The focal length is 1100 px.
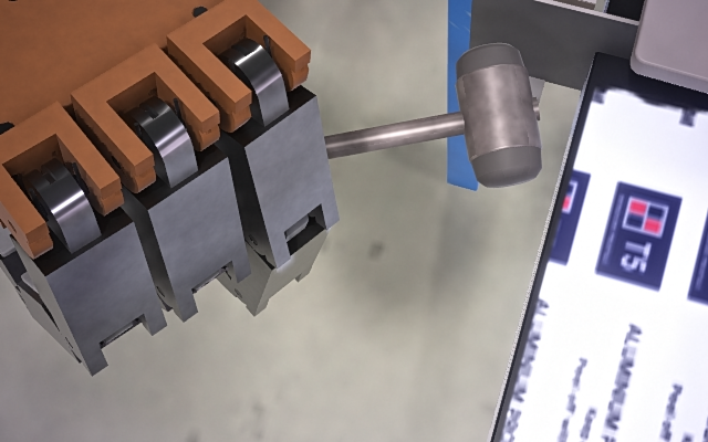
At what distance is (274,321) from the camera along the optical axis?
4.467 ft

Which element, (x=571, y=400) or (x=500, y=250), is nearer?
(x=571, y=400)

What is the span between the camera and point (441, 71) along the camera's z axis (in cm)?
141.5

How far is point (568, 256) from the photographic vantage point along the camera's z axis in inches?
18.81

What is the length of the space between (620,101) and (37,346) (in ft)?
3.44

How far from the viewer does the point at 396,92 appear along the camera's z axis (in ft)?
4.64

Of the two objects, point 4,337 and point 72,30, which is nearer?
point 72,30

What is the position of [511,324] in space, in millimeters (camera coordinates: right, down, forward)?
(192, 126, 1337)

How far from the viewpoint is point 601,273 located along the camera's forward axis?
0.47 m

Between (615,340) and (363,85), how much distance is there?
982 mm

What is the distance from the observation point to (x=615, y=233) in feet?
1.57

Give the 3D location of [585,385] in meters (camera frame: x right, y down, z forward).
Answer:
(0.098, 0.070, 0.465)

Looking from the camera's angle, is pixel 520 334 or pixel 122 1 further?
pixel 520 334

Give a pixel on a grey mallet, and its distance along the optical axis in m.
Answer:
[501, 98], 0.455 m

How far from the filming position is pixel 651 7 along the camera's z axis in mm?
445

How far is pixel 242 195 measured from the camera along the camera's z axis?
0.38 m

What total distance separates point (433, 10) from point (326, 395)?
0.52 m

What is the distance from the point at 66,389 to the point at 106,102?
43.33 inches
